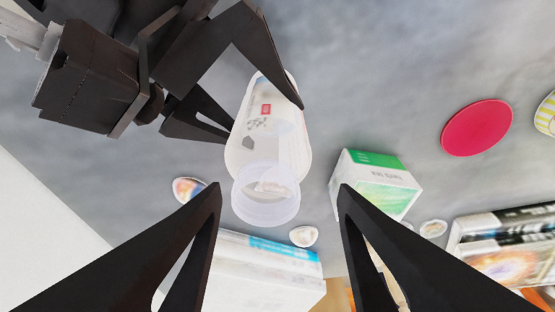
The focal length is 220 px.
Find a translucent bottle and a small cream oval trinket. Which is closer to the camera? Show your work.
Translucent bottle: at (269, 136), depth ≈ 12.4 cm
Small cream oval trinket: at (299, 238), depth ≈ 43.2 cm
Compare the depths: 12.4 < 43.2
Closer to the camera: translucent bottle
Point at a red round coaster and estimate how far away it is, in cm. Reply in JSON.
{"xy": [479, 117], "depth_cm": 28.7}
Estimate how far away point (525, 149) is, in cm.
31.9
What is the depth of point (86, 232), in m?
0.423
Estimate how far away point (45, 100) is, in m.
0.063
